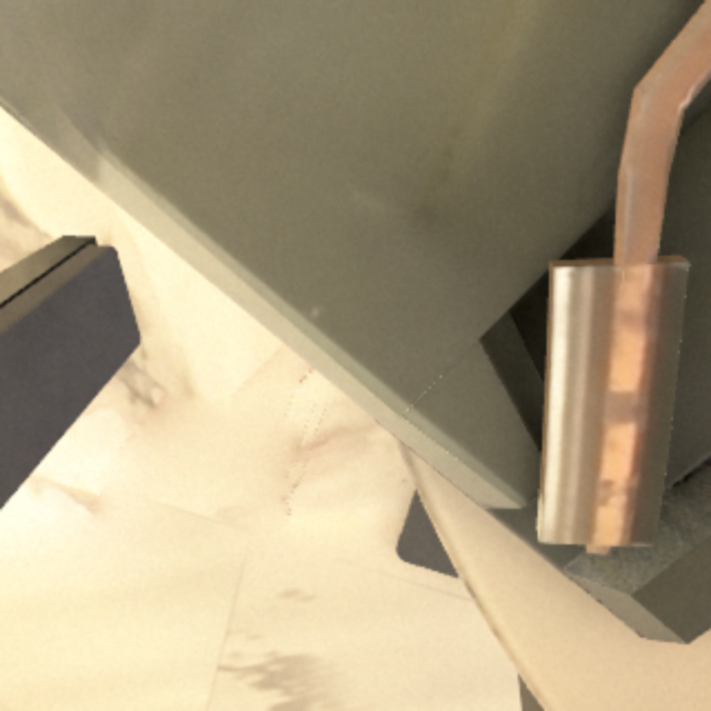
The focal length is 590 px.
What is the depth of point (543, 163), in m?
0.120
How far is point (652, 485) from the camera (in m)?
0.135
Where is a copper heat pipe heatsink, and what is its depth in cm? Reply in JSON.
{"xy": [609, 463], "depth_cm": 13.3}
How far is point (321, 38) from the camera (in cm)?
11.9
